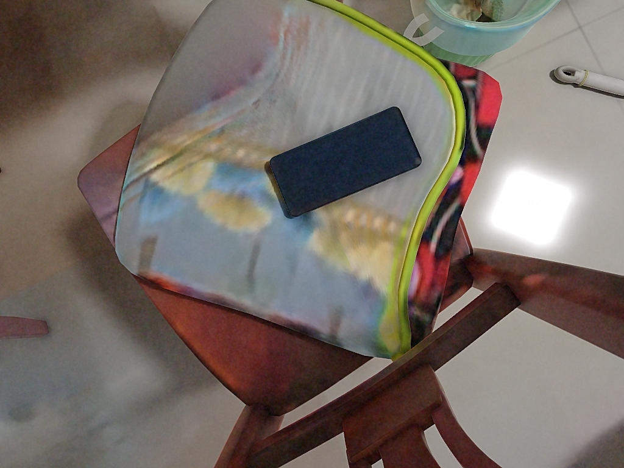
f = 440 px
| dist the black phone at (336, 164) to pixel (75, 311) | 31.9 in |
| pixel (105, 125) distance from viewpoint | 39.8 in |
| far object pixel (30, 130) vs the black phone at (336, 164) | pixel (30, 130) |
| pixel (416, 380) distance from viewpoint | 15.1 in |
